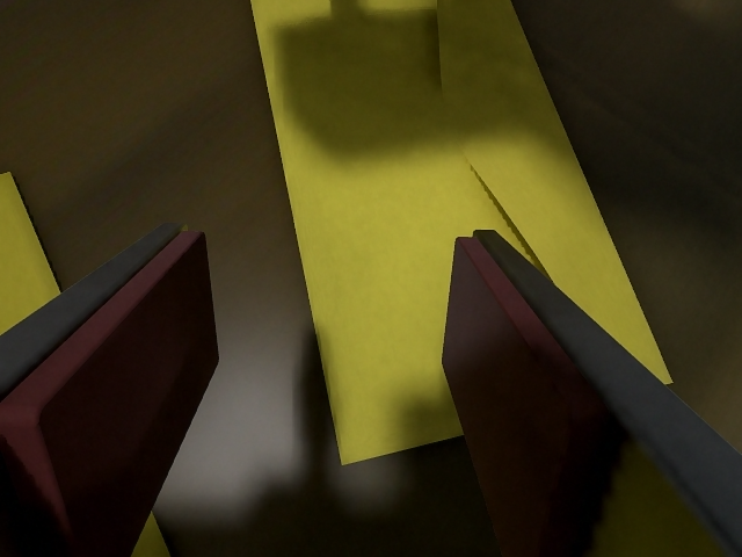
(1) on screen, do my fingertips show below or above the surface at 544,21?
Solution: Below
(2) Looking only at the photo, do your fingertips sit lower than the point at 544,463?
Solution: No
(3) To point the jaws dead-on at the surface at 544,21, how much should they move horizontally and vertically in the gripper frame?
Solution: Right by 0.089 meters / up by 0.055 meters
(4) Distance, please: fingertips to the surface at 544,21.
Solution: About 0.192 meters
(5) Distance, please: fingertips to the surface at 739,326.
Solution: About 0.163 meters
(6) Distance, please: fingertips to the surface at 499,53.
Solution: About 0.158 meters
